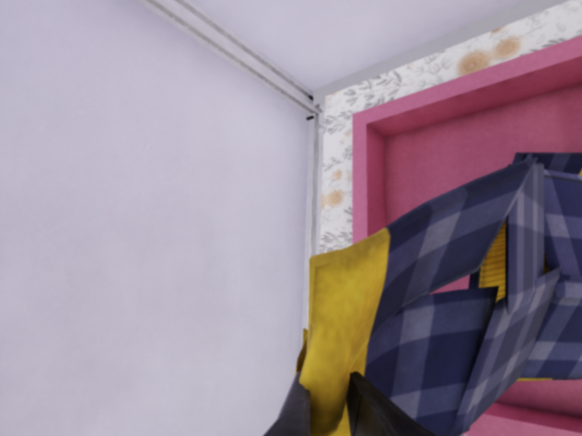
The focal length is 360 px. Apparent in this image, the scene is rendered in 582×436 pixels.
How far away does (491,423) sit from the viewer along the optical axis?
1.101ft

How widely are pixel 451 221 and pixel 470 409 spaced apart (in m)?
0.104

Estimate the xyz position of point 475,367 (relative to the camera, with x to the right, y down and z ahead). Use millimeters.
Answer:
(79, 64, 155)

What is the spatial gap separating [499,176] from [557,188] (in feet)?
0.477

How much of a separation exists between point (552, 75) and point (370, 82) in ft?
0.839

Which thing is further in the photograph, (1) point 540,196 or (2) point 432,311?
(1) point 540,196

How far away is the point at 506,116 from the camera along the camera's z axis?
0.434 m

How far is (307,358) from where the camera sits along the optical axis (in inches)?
3.74

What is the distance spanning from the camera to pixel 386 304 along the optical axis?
120 mm

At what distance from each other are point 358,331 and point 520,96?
1.424 ft

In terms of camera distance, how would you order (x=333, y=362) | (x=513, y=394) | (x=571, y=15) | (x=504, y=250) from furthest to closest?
(x=571, y=15)
(x=513, y=394)
(x=504, y=250)
(x=333, y=362)

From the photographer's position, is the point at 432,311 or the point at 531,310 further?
the point at 531,310

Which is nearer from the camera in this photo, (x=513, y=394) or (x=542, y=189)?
(x=542, y=189)

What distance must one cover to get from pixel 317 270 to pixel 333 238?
0.474 m

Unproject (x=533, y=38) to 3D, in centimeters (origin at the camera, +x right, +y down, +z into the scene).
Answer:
(29.1, -21.6, 43.6)

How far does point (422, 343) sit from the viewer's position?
0.477 feet

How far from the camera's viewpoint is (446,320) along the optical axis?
0.147 metres

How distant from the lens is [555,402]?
35.2cm

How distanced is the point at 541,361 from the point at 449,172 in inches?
11.29

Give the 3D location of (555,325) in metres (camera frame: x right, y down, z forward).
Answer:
(0.153, 0.062, 0.211)

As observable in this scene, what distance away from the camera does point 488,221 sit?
5.10 inches

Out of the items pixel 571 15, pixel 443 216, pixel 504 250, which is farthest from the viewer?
pixel 571 15

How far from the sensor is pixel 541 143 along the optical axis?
1.326ft
